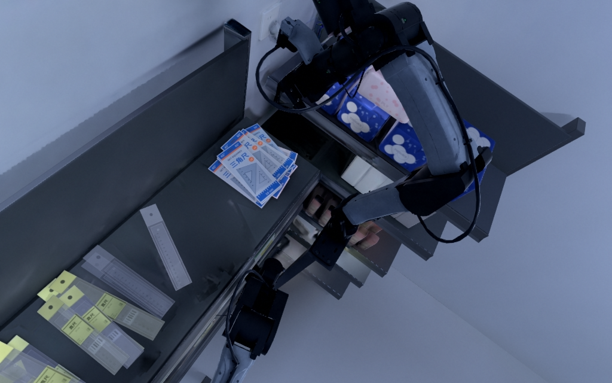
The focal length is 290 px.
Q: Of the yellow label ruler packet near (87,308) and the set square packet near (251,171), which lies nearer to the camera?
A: The yellow label ruler packet.
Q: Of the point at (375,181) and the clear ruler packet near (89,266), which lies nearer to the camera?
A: The clear ruler packet near (89,266).
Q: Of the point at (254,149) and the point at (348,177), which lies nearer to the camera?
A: The point at (254,149).
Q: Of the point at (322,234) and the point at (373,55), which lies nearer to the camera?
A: The point at (373,55).
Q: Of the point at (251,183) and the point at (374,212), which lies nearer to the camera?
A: The point at (374,212).
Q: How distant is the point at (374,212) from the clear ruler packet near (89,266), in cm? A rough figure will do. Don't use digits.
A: Sixty-four centimetres.
